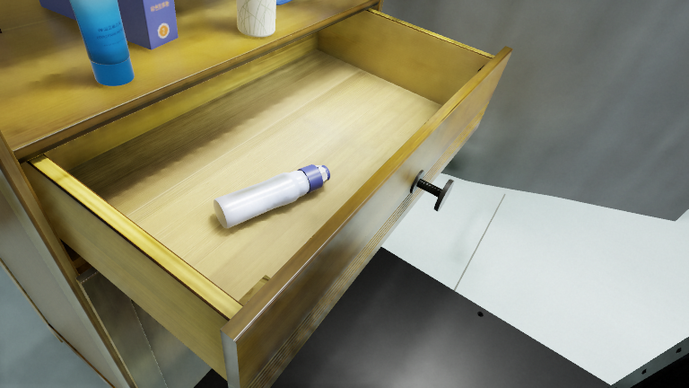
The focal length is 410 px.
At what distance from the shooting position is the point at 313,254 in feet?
0.93

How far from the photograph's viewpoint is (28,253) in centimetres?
48.5

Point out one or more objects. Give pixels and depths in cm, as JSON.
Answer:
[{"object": "bottle", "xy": [258, 200], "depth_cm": 43.2}]

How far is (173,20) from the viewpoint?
1.474ft

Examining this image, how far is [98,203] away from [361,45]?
1.740 feet

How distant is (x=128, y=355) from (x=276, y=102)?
1.323 ft

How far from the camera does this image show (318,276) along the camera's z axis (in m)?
0.31

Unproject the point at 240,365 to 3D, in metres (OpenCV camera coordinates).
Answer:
(-0.066, 0.109, 0.258)

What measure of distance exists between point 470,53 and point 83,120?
51.5 centimetres

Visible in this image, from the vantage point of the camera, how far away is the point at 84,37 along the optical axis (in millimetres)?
346

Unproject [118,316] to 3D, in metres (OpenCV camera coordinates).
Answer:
(-0.265, 0.144, 0.476)

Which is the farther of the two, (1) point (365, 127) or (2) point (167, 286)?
(1) point (365, 127)

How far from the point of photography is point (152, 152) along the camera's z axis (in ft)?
1.65

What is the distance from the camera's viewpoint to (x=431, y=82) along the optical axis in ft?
2.21

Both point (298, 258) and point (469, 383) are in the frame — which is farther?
point (469, 383)

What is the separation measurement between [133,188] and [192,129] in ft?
0.41

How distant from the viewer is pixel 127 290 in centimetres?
36.5

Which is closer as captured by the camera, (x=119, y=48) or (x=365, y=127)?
(x=119, y=48)
